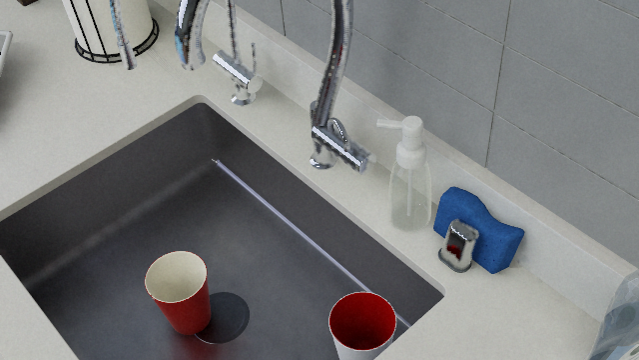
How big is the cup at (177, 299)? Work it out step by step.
True size ≈ 12.8 cm
Edge pixels: (173, 252), (181, 333)
Size in the image = √((181 - 173)² + (333 - 252)²) = 81 px
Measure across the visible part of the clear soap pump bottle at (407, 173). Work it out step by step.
True size ≈ 5.1 cm
Edge pixels: (390, 176), (429, 171)
Size in the image = √((429 - 390)² + (176 - 171)²) = 39 px
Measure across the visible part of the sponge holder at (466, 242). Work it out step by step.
True size ≈ 4.1 cm
Edge pixels: (444, 239), (474, 252)
Size in the image = √((474 - 444)² + (252 - 239)²) = 33 px
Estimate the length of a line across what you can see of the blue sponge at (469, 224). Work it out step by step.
True size ≈ 11.8 cm
Edge pixels: (439, 202), (514, 256)
Size in the image = √((514 - 439)² + (256 - 202)²) = 92 px
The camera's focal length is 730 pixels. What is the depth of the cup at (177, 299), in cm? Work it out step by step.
Depth = focal length · true size / size in the image = 730 · 12.8 / 81 = 115.4 cm
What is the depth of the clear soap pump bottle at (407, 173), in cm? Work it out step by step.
Depth = focal length · true size / size in the image = 730 · 5.1 / 39 = 95.5 cm
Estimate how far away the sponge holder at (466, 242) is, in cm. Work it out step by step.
Depth = focal length · true size / size in the image = 730 · 4.1 / 33 = 90.7 cm
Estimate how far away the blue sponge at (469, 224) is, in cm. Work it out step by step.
Depth = focal length · true size / size in the image = 730 · 11.8 / 92 = 93.6 cm
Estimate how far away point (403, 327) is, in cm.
108.8
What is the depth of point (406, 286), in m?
1.029
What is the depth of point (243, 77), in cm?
112.4
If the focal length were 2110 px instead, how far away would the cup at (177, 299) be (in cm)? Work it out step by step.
Depth = focal length · true size / size in the image = 2110 · 12.8 / 81 = 333.4 cm
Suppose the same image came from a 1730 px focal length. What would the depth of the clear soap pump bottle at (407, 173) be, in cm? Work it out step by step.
Depth = focal length · true size / size in the image = 1730 · 5.1 / 39 = 226.2 cm
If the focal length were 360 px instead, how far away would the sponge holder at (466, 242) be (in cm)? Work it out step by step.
Depth = focal length · true size / size in the image = 360 · 4.1 / 33 = 44.7 cm
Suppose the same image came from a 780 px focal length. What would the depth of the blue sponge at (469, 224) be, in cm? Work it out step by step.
Depth = focal length · true size / size in the image = 780 · 11.8 / 92 = 100.0 cm
